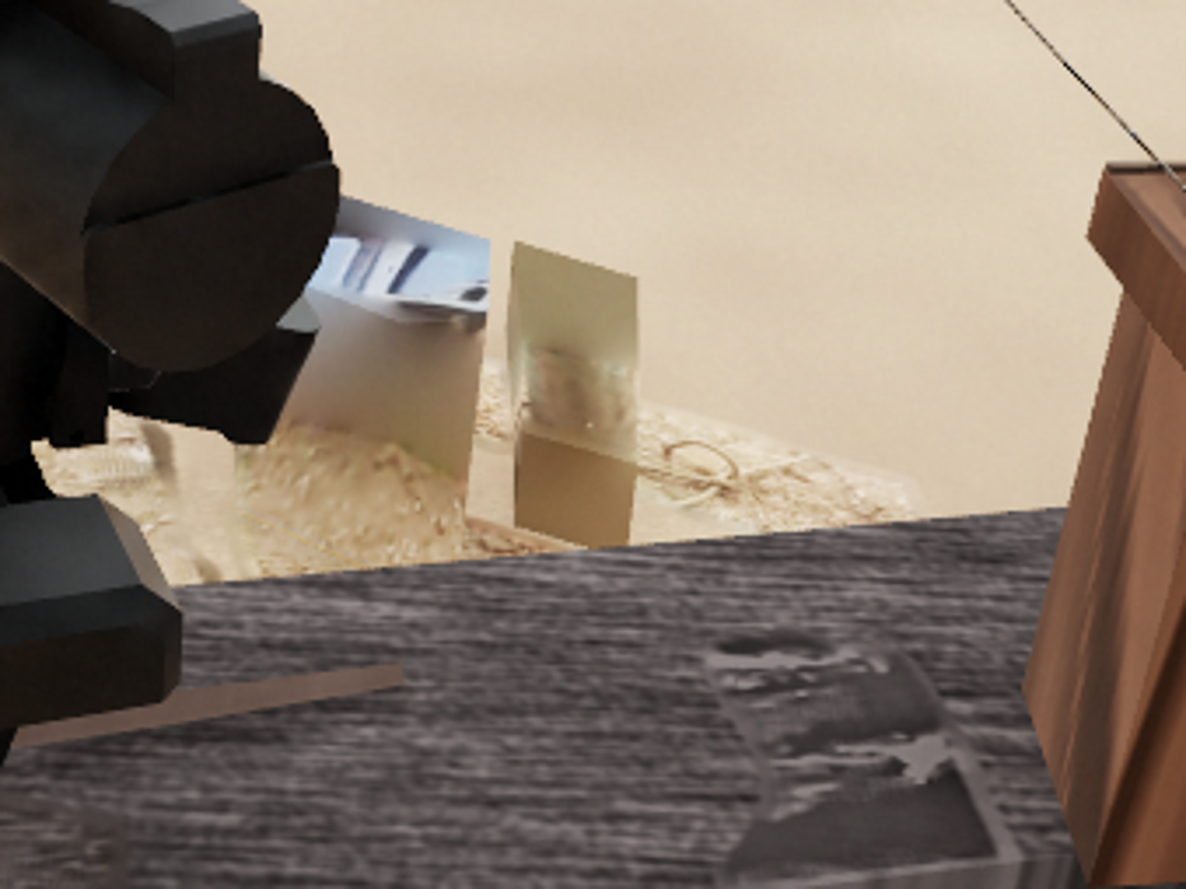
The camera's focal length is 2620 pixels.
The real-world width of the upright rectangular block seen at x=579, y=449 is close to 0.4 feet.
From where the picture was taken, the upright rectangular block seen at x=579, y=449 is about 7.4 feet away.
